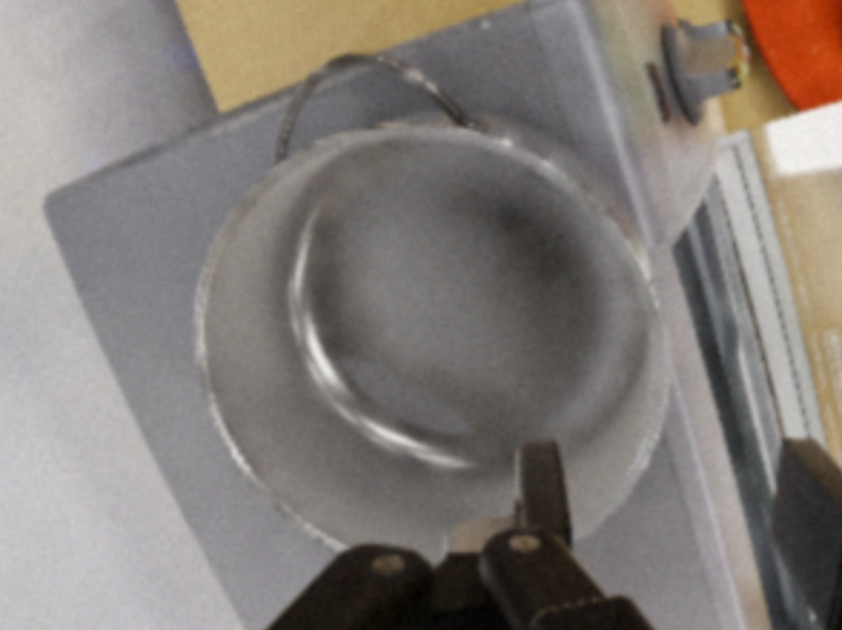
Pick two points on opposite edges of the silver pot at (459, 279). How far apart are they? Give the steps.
Actual size ≈ 12.0 cm
Edges: (219, 232), (653, 449)
Size in the image = √((653 − 219)² + (449 − 232)²) = 485 px
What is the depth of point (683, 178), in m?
0.282
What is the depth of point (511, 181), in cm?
25.4
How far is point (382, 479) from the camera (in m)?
0.274
